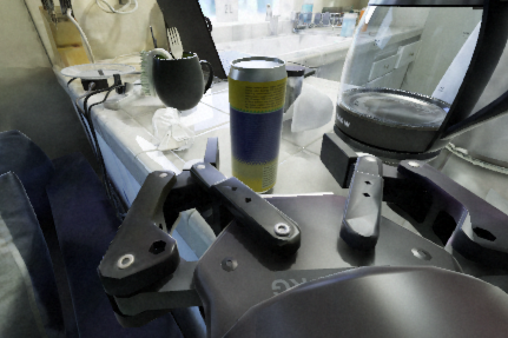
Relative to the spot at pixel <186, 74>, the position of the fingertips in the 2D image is lower.
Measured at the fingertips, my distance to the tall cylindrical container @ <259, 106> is 51 mm.
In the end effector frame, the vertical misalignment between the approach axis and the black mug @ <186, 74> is 3 mm up.
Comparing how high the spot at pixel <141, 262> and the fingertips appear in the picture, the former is lower.
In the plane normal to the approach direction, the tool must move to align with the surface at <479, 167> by 304 mm to the right and 87 mm down.
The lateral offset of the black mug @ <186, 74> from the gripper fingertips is 109 mm to the left.
